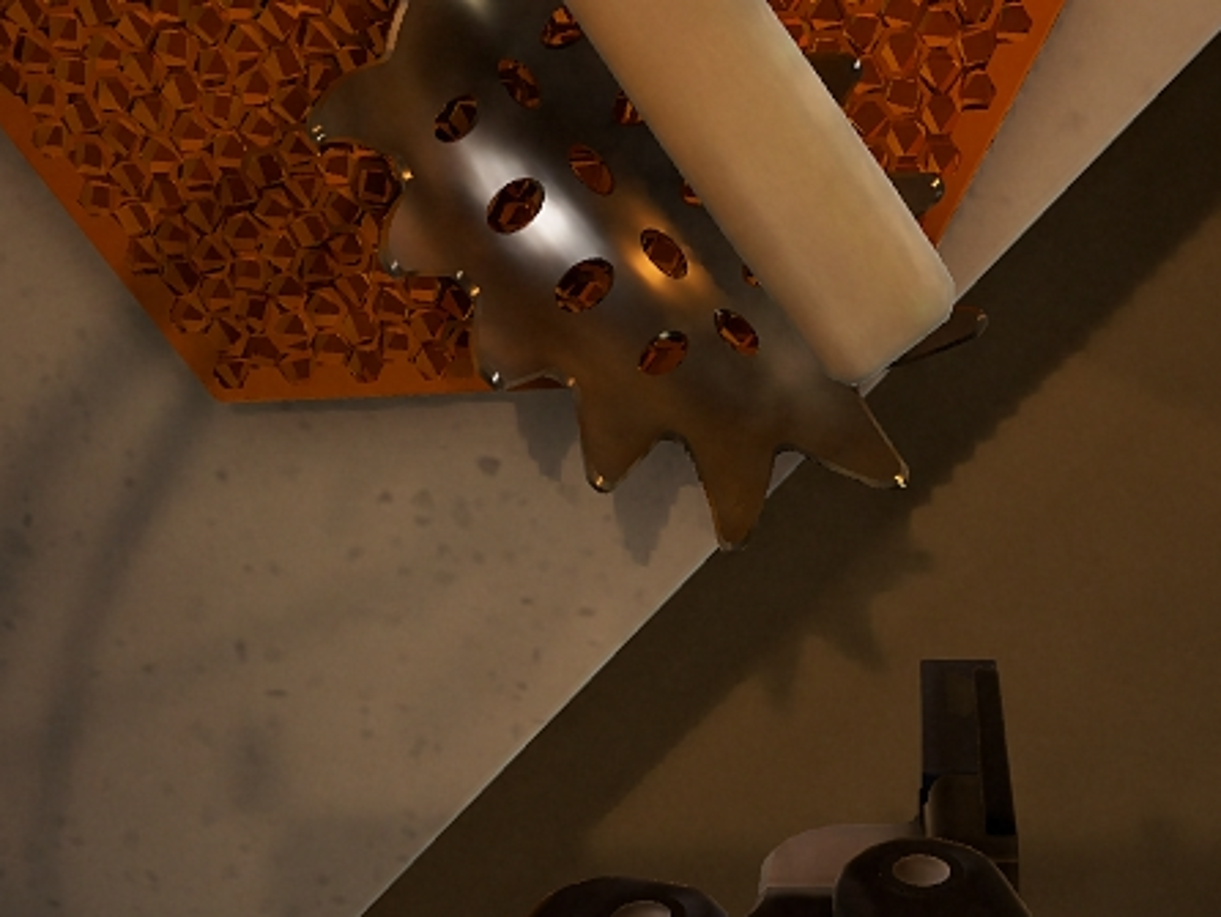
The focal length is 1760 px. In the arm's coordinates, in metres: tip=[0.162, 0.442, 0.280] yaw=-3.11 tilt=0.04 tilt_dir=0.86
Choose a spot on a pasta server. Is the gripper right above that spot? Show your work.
Pasta server: at (839, 433)
Going straight down, the gripper lands at: (1052, 214)
Error right in the picture ≈ -0.040 m
Error up in the picture ≈ 0.008 m (as if seen from straight overhead; perspective puts the point's pixel below the landing spot)
Picture right, in the arm's axes = (cos(yaw), sin(yaw)) = (cos(-3.11), sin(-3.11)) = (-1.000, -0.032)
Picture up, in the arm's axes = (-sin(yaw), cos(yaw)) = (0.032, -1.000)
Move = error right × picture right + error up × picture up = -0.040 × (-1.000, -0.032) + 0.008 × (0.032, -1.000) = (0.040, -0.007) m
New position = tip + move = (0.162, 0.442) + (0.040, -0.007) = (0.202, 0.435) m
Length of the move = √(0.040² + (-0.007)²) = 0.041 m
Lined up (within 0.02 m)? 0.041 ≥ 0.02, so no
